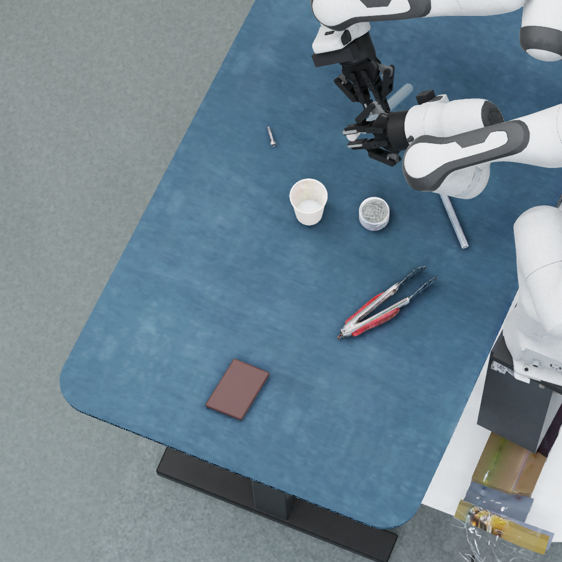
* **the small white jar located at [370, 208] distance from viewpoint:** 15 ft
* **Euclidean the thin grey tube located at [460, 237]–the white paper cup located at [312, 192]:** 1 ft
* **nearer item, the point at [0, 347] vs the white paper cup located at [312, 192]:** The white paper cup located at [312, 192]
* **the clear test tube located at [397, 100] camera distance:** 15 ft
